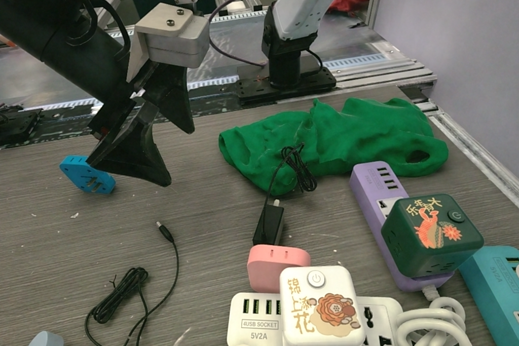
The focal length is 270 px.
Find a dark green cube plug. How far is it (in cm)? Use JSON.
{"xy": [413, 249], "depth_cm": 22.9}
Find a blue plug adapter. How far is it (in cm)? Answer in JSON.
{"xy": [90, 180], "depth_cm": 37.2}
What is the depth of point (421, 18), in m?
0.568
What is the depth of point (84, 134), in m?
0.509
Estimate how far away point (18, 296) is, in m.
0.310
